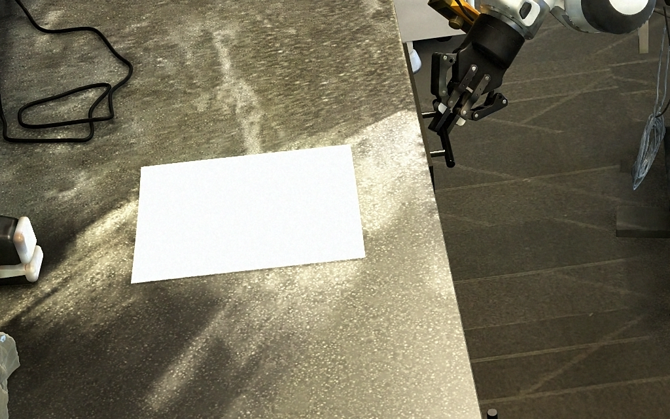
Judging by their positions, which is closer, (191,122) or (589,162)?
(191,122)

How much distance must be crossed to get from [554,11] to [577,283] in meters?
0.918

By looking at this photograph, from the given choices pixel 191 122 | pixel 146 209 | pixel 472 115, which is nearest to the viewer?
pixel 146 209

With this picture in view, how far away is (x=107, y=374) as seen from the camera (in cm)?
143.2

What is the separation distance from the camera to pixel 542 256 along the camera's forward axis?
2820 millimetres

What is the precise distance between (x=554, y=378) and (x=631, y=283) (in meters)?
0.305

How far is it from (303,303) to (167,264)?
17.7cm

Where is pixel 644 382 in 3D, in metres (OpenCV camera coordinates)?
(0.570, 0.319, 2.513)

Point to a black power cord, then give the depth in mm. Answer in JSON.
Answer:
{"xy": [108, 44], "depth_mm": 1961}

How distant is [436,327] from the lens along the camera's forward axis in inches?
56.60

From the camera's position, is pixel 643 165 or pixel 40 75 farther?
pixel 643 165

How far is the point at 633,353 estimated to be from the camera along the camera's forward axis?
8.449 ft

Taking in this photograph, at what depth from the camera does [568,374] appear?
2551 mm

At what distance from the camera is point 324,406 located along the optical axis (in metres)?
1.364

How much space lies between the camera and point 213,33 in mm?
1966

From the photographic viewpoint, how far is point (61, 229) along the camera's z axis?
1.638 m

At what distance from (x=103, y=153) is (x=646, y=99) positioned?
1.803 metres

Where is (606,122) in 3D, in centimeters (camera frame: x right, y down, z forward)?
(63.1, -20.3, 316.6)

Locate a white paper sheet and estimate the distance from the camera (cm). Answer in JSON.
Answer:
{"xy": [182, 234], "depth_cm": 160.2}
